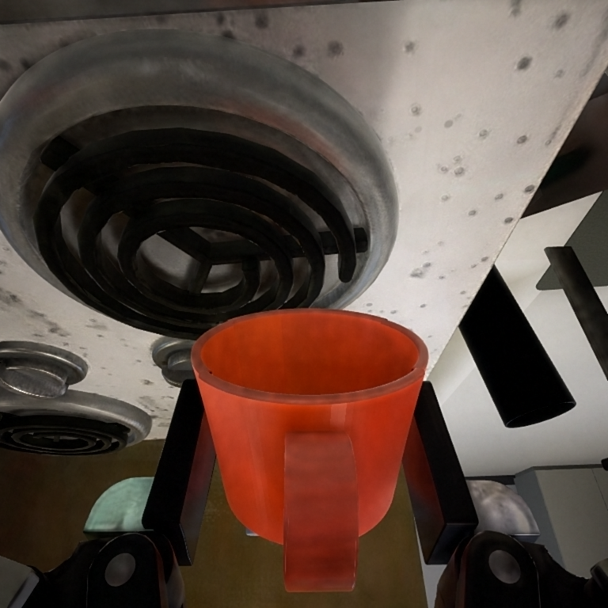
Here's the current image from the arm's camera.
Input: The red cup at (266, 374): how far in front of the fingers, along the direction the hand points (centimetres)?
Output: approximately 1.1cm
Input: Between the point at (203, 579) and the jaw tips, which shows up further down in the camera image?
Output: the point at (203, 579)
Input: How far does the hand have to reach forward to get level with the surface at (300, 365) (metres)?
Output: approximately 0.015m
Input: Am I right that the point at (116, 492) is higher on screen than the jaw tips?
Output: no
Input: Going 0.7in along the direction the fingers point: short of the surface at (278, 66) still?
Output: yes
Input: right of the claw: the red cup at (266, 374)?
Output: no
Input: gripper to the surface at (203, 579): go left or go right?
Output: left
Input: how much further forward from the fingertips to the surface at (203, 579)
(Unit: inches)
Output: approximately 1.6in
